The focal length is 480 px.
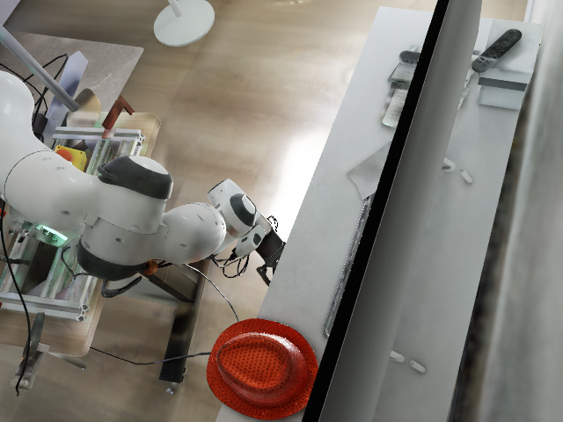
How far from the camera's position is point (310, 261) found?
1164mm

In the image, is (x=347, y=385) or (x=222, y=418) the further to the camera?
(x=222, y=418)

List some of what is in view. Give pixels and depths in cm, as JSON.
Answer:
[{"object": "black television", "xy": [419, 133], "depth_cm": 59.1}, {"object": "red sequined hat", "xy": [265, 356], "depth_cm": 100.2}, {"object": "white carton", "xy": [492, 98], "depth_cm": 122.2}, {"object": "white box", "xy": [512, 84], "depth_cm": 115.2}]

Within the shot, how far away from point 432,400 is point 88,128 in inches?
41.82

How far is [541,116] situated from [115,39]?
7.281 feet

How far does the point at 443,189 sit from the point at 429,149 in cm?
55.0

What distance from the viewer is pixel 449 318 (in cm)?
104.4

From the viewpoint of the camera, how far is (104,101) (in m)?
2.386

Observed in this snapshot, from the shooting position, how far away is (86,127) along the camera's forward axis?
50.83 inches

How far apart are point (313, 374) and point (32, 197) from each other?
2.171 feet

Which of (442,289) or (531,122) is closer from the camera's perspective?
(442,289)

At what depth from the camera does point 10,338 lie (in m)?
1.121

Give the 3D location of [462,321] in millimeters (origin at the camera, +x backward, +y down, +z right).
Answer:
(-1036, 236, 387)

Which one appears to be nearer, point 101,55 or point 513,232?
point 513,232

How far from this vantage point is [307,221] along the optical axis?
1212mm

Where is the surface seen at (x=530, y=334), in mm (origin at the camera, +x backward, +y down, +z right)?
(-687, 175, 352)

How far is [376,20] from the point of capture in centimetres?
145.0

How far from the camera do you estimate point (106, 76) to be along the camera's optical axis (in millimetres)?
2461
